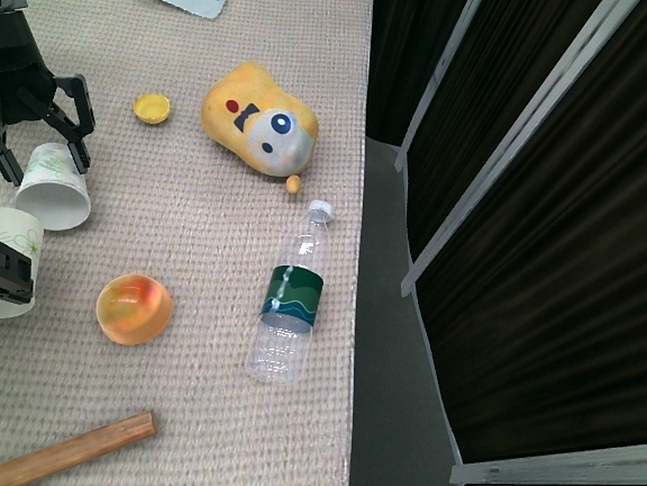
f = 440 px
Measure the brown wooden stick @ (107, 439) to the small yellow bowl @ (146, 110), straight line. 43.3 cm
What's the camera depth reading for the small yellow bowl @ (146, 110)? 63.5 cm
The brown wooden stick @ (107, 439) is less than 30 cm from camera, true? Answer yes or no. no
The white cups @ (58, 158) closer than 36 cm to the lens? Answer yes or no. no
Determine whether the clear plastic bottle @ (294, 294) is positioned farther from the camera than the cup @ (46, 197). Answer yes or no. no
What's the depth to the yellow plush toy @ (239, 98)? 53.9 cm
